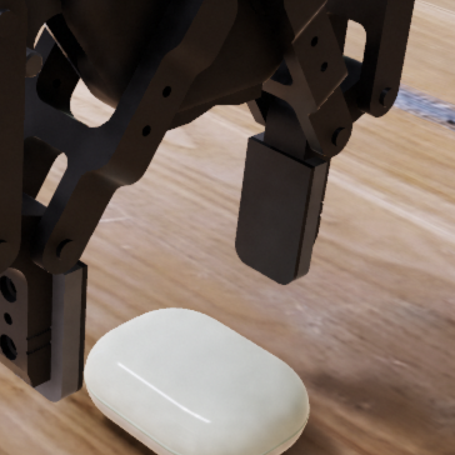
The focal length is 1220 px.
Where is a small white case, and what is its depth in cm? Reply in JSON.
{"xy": [175, 374], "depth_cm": 31.6}
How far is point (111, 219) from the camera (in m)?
0.425
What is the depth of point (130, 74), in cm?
25.0
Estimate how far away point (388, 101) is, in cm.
31.8
